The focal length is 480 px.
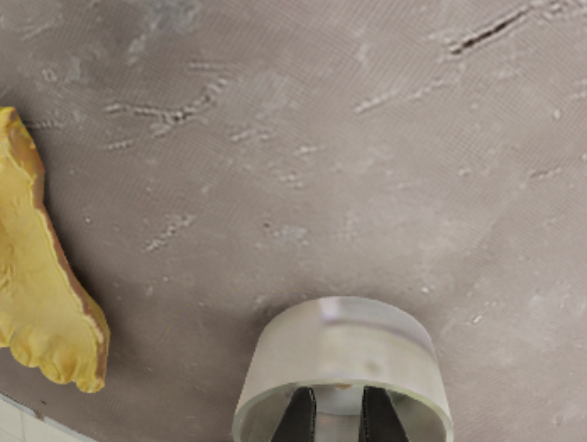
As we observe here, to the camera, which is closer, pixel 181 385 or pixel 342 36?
pixel 342 36

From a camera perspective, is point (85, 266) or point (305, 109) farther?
point (85, 266)

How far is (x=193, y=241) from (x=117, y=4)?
0.049 meters

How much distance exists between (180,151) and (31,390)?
0.113 metres

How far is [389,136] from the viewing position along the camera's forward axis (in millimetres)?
81

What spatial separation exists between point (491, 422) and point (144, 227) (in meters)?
0.106

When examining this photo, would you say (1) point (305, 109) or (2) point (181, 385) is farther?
(2) point (181, 385)

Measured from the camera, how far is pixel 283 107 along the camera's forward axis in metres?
0.081

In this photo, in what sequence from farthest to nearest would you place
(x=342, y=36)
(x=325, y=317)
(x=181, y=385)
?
(x=181, y=385)
(x=325, y=317)
(x=342, y=36)

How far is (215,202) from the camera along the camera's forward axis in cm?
9.2

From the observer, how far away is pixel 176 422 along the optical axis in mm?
135

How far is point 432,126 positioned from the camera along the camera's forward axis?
0.079 meters

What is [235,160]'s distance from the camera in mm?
87

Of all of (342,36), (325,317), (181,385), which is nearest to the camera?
(342,36)

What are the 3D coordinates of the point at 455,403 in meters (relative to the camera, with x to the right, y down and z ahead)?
(0.042, 0.050, 0.118)

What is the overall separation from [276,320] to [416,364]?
0.032 m

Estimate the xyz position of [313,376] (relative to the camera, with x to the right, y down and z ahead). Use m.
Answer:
(0.003, 0.027, 0.081)

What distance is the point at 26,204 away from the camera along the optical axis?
9.4 centimetres

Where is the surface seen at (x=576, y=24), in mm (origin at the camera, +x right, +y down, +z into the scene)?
(48, -32, 66)

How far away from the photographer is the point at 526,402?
116 mm

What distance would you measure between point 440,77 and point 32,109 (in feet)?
0.261

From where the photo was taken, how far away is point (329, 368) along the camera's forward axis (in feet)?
0.270

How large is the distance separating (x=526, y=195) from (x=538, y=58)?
27 mm
